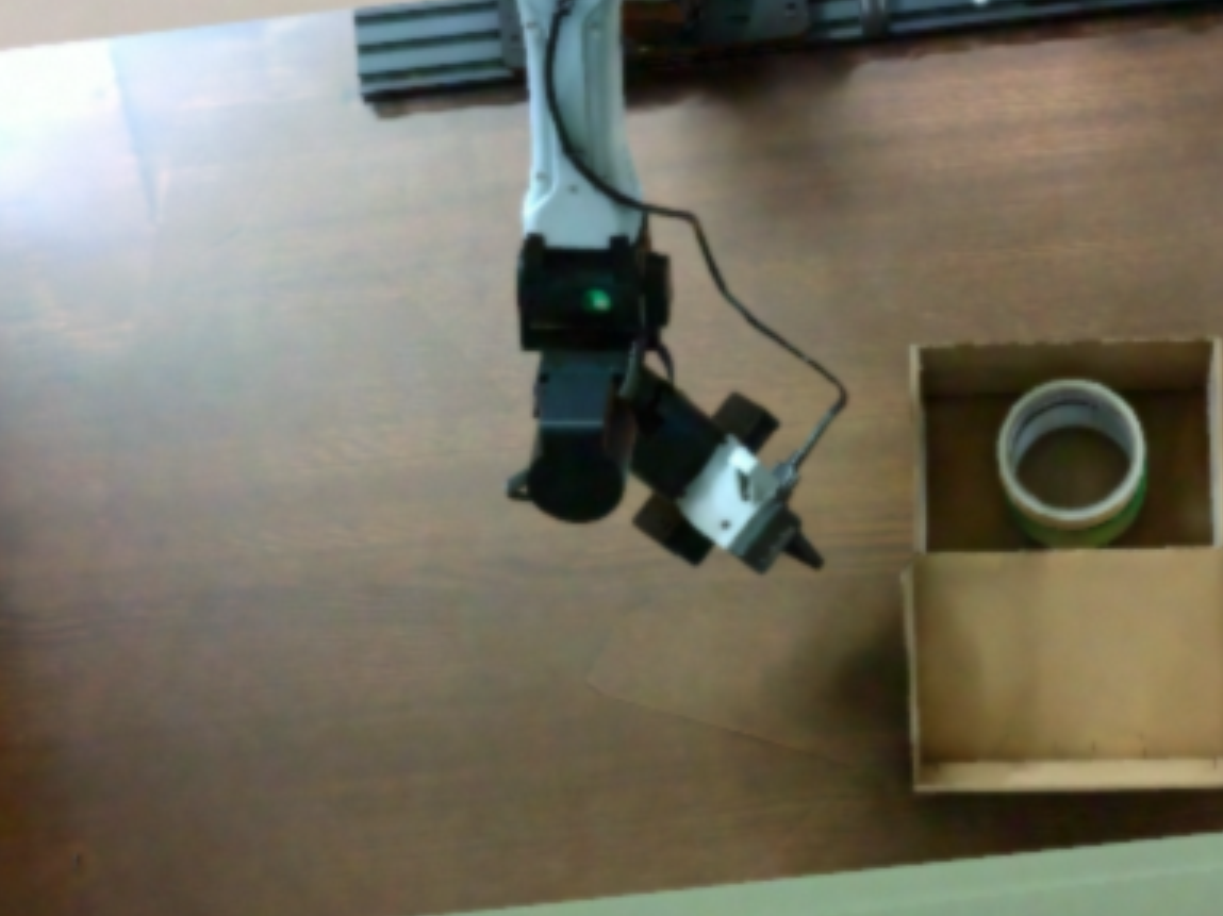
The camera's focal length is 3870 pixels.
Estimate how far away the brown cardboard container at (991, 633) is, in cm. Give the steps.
Physical size: about 28.1 cm
Opposite edges: (1069, 342), (1069, 790)
Size in the image = 790 - 342 = 448 px
Distance = focal length * physical size / size in the image = 3870 * 28.1 / 448 = 242.7 cm
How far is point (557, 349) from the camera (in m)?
2.236
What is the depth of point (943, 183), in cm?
251.7
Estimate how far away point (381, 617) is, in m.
2.478
